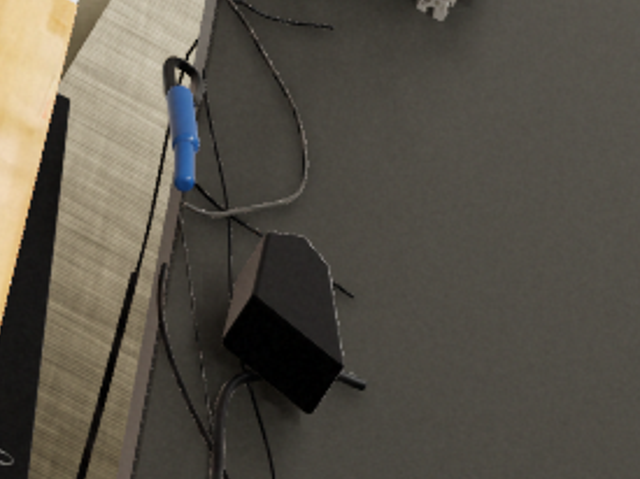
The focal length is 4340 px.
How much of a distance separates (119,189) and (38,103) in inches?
62.23

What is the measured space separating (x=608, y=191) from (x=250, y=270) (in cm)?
59.0

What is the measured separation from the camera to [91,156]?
4661 mm

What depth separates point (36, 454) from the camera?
412.3 centimetres

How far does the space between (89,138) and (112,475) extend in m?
0.627

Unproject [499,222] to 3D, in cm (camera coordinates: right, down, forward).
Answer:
(13.8, -1.3, 334.2)

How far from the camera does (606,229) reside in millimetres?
3435

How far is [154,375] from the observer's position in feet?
9.442

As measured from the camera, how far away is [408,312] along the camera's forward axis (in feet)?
10.308

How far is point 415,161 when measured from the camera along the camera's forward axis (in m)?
3.350

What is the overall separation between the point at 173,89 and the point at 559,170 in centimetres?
43.6

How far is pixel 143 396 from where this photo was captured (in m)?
2.859

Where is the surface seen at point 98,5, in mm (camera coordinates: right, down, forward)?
(-184, -194, 3604)

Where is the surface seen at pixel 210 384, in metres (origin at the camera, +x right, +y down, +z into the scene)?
(-0.073, 0.097, 2.907)

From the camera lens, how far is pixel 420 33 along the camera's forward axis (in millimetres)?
3547

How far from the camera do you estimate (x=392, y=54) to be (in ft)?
11.435

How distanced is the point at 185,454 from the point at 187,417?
0.149ft

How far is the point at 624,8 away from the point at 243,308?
988 mm
